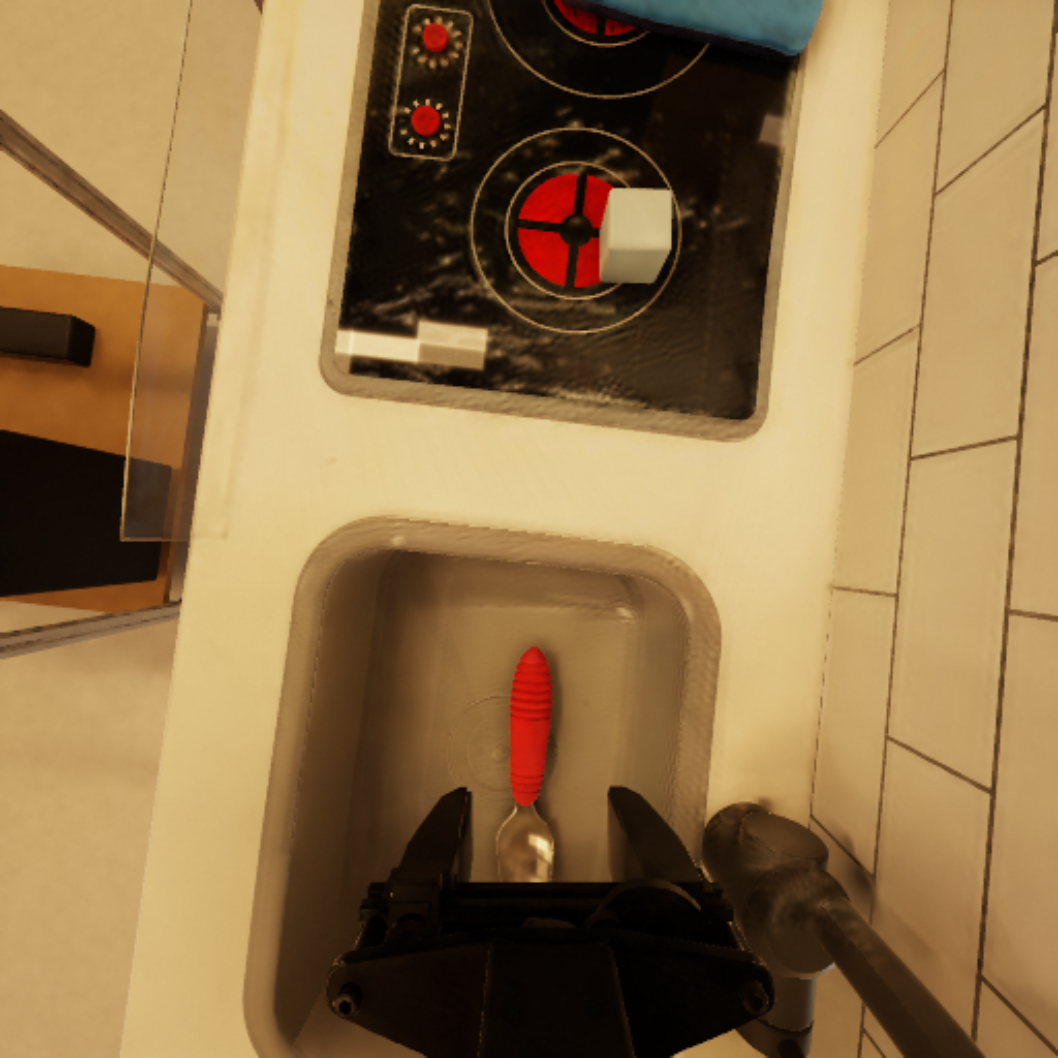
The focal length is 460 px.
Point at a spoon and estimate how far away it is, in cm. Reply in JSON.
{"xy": [532, 718], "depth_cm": 24.7}
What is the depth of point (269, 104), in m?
0.204
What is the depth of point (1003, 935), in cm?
12.1
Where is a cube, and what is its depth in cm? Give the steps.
Location: (633, 244)
Endpoints: (599, 235), (671, 235)
Apparent size = 671 - 599 = 72 px
Actual size ~ 2.9 cm
Distance = focal length * actual size / apparent size = 460 * 2.9 / 72 = 18.5 cm
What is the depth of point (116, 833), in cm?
70.9
